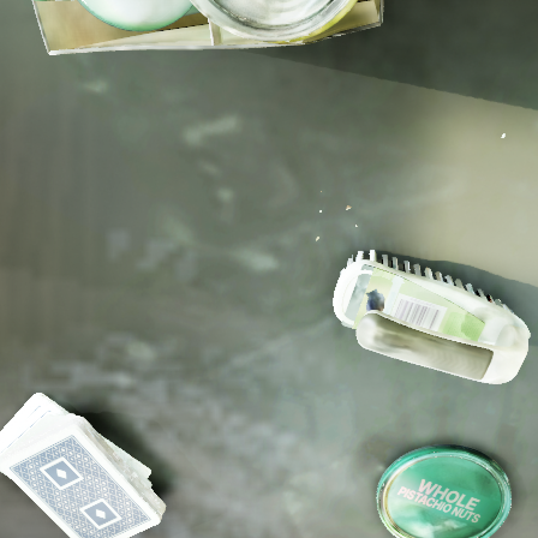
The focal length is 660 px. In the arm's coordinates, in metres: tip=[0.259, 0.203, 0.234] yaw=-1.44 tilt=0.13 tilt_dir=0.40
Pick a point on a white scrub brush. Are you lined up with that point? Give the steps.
White scrub brush: pixel (369, 290)
Going straight down, the gripper lands at: (358, 162)
Error right in the picture ~ 0.006 m
Error up in the picture ~ -0.059 m
Picture right, in the arm's axes = (cos(yaw), sin(yaw)) = (cos(-1.44), sin(-1.44)) = (0.130, -0.991)
Picture up, in the arm's axes = (-sin(yaw), cos(yaw)) = (0.991, 0.130)
Move = error right * picture right + error up * picture up = 0.006 * (0.130, -0.991) + (-0.059) * (0.991, 0.130) = (-0.058, -0.014) m
Goal = tip + move = (0.259, 0.203) + (-0.058, -0.014) = (0.201, 0.189) m
Length of the move = sqrt((-0.058)**2 + (-0.014)**2) = 0.060 m
Lined up (within 0.02 m)? 0.060 >= 0.02, so no
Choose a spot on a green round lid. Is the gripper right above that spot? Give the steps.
Green round lid: pixel (413, 501)
Going straight down, the gripper lands at: (358, 162)
Error right in the picture ~ 0.038 m
Error up in the picture ~ -0.225 m
Picture right, in the arm's axes = (cos(yaw), sin(yaw)) = (cos(-1.44), sin(-1.44)) = (0.130, -0.991)
Picture up, in the arm's axes = (-sin(yaw), cos(yaw)) = (0.991, 0.130)
Move = error right * picture right + error up * picture up = 0.038 * (0.130, -0.991) + (-0.225) * (0.991, 0.130) = (-0.218, -0.067) m
Goal = tip + move = (0.259, 0.203) + (-0.218, -0.067) = (0.041, 0.136) m
Length of the move = sqrt((-0.218)**2 + (-0.067)**2) = 0.228 m
Lined up (within 0.02 m)? 0.228 >= 0.02, so no
